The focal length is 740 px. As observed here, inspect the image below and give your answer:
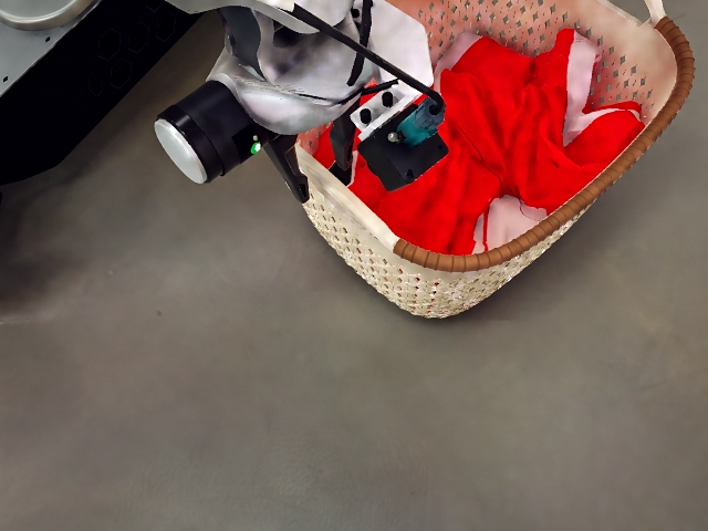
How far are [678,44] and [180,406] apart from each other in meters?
0.462

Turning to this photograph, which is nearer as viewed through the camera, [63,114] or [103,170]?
[63,114]

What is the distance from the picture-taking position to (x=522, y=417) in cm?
57.3

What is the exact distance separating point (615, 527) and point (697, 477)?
7.5 centimetres

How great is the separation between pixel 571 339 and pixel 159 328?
1.103 feet

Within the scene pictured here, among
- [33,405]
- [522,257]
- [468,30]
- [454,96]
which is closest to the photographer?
[522,257]

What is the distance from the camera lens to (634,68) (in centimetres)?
72.8

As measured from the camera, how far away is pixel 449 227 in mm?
567

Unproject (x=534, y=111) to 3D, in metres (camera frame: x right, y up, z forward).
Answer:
(0.145, 0.124, 0.594)

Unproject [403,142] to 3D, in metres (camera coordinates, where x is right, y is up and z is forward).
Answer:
(0.023, 0.058, 0.351)

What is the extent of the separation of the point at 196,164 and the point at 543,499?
36.2cm

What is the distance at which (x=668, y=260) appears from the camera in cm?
63.3

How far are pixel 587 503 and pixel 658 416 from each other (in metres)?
0.091

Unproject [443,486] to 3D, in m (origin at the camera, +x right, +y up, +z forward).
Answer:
(0.066, -0.164, 0.551)

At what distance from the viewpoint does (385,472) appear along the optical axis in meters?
0.555

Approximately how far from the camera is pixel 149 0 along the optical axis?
63.6 cm

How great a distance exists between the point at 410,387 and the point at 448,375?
32 mm

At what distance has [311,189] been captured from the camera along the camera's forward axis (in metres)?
0.534

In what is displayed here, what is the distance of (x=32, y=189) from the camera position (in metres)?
0.668

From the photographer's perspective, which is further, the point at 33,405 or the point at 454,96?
the point at 454,96

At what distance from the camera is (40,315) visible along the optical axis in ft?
2.012

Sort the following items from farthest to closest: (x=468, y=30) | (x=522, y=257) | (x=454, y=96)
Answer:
1. (x=468, y=30)
2. (x=454, y=96)
3. (x=522, y=257)

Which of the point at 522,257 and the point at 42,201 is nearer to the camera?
the point at 522,257
